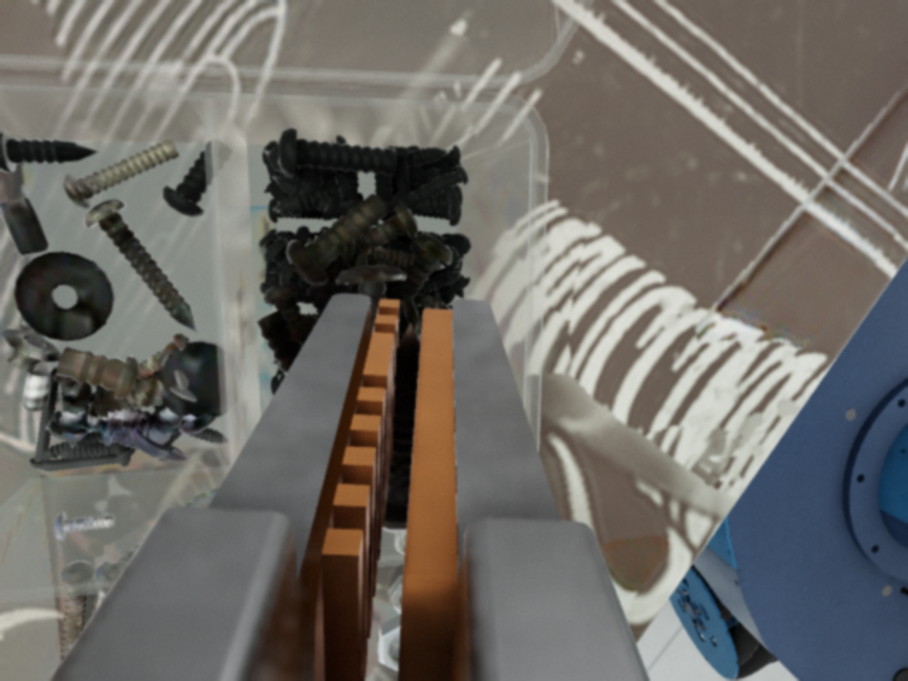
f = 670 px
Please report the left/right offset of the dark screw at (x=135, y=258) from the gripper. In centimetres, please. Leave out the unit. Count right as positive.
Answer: -5
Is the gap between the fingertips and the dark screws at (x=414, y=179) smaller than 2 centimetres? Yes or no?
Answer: No.
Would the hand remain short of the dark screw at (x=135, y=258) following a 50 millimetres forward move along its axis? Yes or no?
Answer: No.
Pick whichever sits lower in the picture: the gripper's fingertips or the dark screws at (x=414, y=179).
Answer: The gripper's fingertips.
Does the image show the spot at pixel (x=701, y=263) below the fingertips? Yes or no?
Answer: No.
